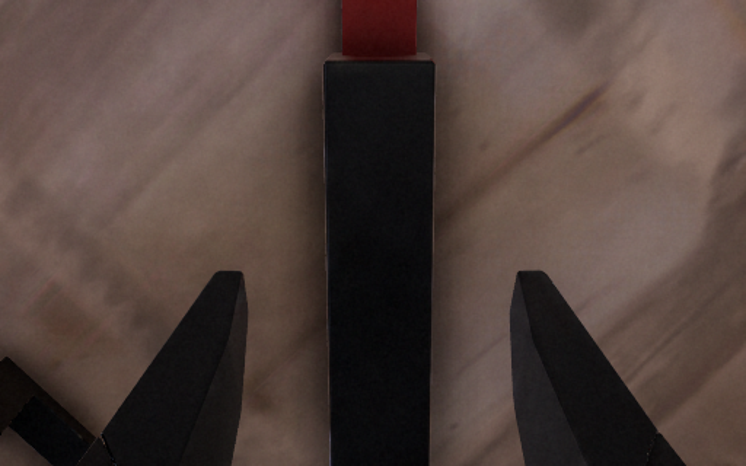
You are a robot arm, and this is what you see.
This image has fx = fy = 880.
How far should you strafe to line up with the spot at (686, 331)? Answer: right by 2.6 inches
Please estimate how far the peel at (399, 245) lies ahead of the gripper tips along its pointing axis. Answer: roughly 0.9 inches
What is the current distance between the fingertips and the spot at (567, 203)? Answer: roughly 2.4 inches
